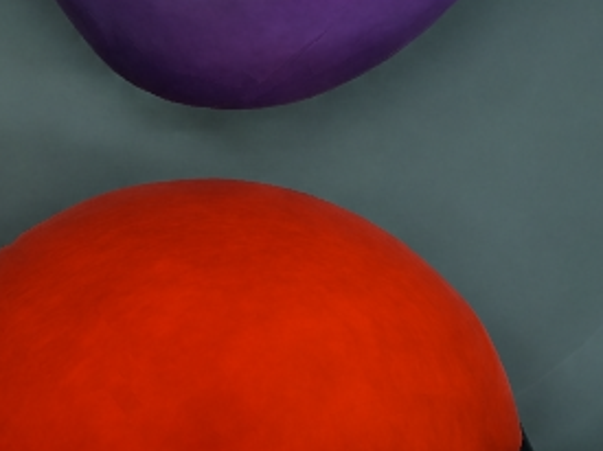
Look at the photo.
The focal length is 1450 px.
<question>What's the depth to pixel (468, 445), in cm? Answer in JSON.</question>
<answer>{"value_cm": 16.3}</answer>
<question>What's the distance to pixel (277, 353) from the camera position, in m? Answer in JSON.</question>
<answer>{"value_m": 0.150}</answer>
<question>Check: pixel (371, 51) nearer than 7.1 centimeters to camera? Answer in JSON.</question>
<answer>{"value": false}</answer>
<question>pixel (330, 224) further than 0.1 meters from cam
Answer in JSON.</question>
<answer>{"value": true}</answer>
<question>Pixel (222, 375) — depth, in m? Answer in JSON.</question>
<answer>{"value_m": 0.148}</answer>
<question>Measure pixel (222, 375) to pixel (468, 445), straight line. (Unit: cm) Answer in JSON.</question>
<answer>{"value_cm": 3.2}</answer>
